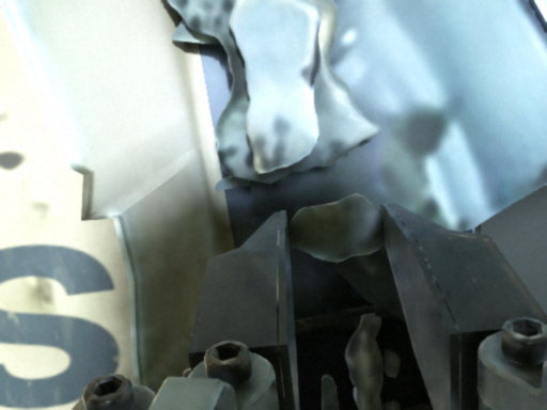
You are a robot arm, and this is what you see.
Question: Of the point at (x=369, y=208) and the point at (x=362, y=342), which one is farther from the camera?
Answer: The point at (x=362, y=342)

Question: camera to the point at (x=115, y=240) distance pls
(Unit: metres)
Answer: About 0.185 m

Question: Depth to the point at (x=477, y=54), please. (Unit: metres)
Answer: About 0.145 m

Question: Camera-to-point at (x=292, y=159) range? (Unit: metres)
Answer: About 0.143 m

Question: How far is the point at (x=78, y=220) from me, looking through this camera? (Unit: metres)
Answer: About 0.185 m

